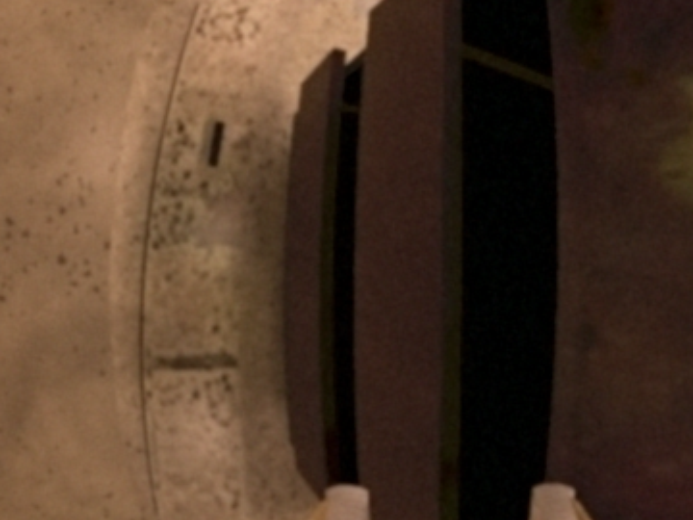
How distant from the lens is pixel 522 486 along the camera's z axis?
467 millimetres

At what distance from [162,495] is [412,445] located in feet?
2.013

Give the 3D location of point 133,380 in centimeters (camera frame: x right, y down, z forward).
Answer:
(-36.9, 21.1, 66.1)

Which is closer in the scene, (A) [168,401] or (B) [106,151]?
(B) [106,151]

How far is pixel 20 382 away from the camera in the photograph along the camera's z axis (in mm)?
577

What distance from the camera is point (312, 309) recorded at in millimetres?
513

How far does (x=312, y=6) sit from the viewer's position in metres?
0.767

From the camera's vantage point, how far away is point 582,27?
16.6 centimetres

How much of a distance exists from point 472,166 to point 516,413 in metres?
0.294

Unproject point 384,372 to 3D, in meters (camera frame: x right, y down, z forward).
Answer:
(0.028, 0.094, 0.348)

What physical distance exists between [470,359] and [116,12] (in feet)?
2.618

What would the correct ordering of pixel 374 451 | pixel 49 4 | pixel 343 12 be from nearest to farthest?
pixel 374 451
pixel 49 4
pixel 343 12

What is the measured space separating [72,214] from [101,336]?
7.81 inches

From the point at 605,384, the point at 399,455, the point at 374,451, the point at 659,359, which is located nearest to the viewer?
the point at 659,359

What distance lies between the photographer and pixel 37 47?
22.19 inches

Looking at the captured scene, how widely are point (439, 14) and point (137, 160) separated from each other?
1.876ft

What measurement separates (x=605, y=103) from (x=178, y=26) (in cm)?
75.6

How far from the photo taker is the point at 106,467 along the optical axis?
633mm

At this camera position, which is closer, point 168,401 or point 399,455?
point 399,455

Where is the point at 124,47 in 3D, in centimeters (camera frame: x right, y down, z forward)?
(-41.7, -34.8, 63.1)

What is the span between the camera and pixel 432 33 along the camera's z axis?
0.940 ft

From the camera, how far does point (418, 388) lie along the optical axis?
0.300m

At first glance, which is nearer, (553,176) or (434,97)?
(434,97)
